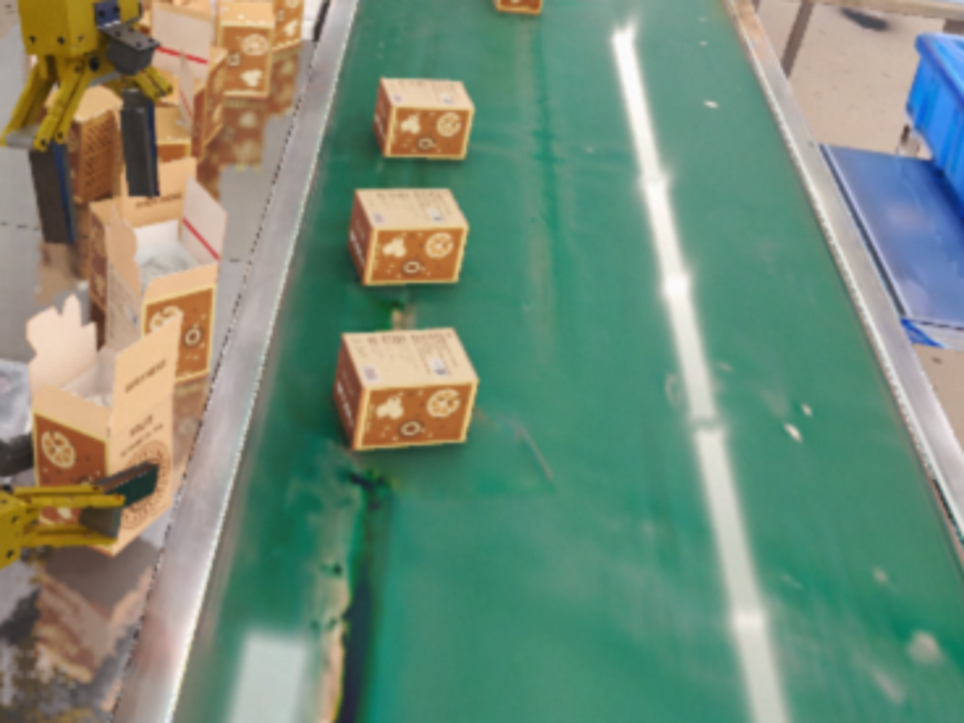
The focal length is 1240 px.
The real-world width of the closed tan box at (428,407) is close to thirteen centimetres.
Looking at the closed tan box at (428,407) and the box at (129,386), what sits nearer the lens is the box.
